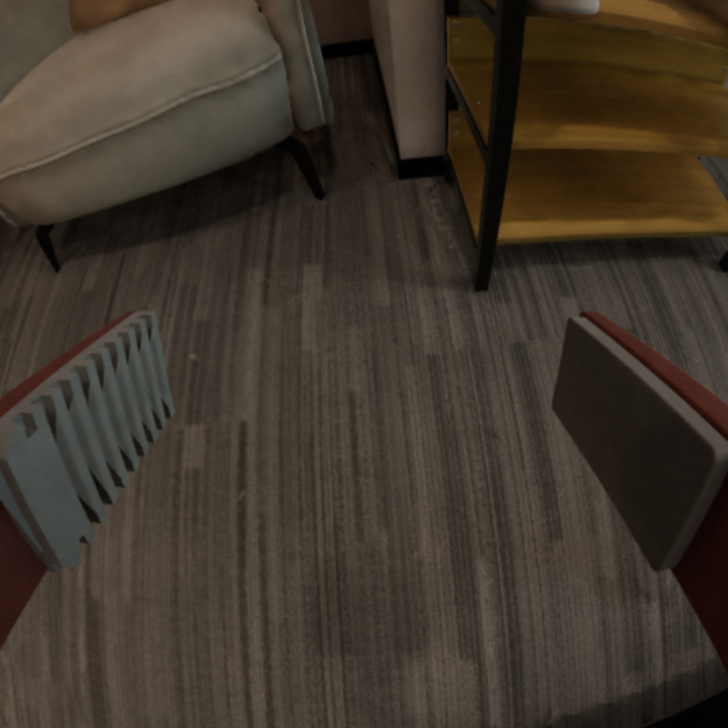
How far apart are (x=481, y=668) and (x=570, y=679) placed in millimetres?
133

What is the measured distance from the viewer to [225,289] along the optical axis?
79.8 cm

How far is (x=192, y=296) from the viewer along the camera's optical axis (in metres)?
0.80

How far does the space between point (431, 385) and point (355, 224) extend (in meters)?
0.36

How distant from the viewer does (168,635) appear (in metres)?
0.54

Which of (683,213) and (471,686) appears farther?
(683,213)

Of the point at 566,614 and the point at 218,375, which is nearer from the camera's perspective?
the point at 566,614

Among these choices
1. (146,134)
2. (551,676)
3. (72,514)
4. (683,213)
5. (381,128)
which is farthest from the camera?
(381,128)

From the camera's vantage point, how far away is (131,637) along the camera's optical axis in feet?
1.77

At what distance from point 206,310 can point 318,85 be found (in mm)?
457

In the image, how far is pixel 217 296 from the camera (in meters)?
0.79

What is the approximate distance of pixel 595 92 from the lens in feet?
1.72

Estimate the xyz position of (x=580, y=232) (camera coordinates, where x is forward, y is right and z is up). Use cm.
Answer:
(64.1, 35.6, 21.4)

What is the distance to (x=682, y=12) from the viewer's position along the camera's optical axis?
1.053ft

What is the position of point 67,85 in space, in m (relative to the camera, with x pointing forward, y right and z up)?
(0.492, -0.479, 0.443)

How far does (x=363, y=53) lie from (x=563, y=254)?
962 mm

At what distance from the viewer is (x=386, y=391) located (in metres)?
0.68
